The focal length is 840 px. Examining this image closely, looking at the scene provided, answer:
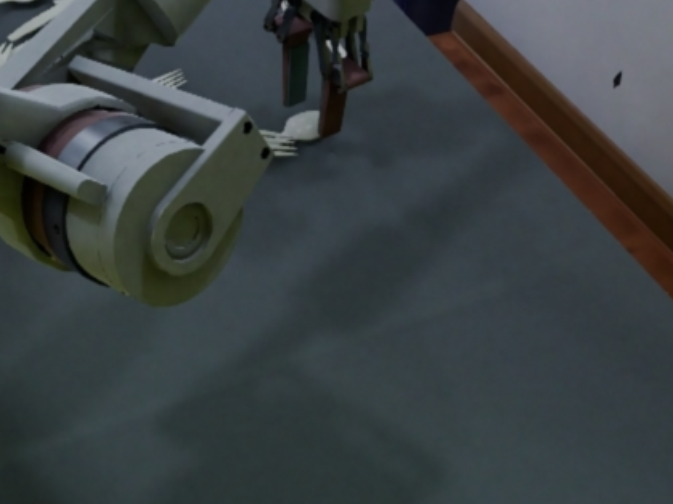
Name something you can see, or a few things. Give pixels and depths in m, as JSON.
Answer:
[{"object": "white plastic spoon", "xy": [307, 132], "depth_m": 0.734}]

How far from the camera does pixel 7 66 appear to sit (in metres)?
0.383

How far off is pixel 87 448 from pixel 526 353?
30.8cm

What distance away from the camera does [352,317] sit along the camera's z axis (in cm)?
61.1

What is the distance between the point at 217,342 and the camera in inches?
22.96

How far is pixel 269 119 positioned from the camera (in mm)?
755

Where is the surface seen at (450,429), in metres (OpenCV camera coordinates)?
(0.076, 0.118, 0.554)

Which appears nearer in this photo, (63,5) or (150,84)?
(150,84)

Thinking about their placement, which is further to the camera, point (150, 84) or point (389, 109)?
point (389, 109)

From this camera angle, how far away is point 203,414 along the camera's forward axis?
543 mm

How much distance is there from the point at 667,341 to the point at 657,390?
5.0cm

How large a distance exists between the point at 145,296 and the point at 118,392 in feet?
0.810

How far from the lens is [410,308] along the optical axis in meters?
0.621

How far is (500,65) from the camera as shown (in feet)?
6.943

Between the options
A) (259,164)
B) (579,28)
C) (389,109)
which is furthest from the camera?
(579,28)

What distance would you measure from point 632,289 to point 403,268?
0.594 ft

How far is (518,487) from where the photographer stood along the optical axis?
1.736 feet

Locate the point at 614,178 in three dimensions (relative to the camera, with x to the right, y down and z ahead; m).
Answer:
(0.615, -0.161, 1.862)
